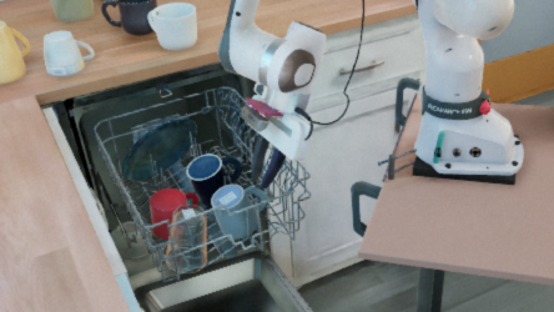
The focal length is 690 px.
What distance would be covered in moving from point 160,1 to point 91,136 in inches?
19.86

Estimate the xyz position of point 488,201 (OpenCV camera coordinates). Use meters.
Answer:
(0.406, 0.087, 1.304)

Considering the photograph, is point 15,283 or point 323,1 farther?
point 323,1

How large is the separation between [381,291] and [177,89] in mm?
921

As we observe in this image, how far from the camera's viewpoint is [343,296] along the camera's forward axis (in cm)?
219.5

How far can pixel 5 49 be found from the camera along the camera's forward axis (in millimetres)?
1519

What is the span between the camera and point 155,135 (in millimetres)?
1598

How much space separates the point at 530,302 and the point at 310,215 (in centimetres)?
75.5

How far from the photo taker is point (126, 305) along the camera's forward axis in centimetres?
94.2

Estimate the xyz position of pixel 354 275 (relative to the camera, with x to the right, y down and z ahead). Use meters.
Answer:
(0.259, 0.396, 2.274)

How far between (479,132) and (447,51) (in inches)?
6.85

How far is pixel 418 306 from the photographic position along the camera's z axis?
4.854ft

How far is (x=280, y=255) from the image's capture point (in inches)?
80.82

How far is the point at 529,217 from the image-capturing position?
1250 millimetres

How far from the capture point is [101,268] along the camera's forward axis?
3.305 ft

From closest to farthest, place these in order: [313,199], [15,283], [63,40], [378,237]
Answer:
[15,283] → [378,237] → [63,40] → [313,199]

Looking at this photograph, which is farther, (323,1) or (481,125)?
(323,1)
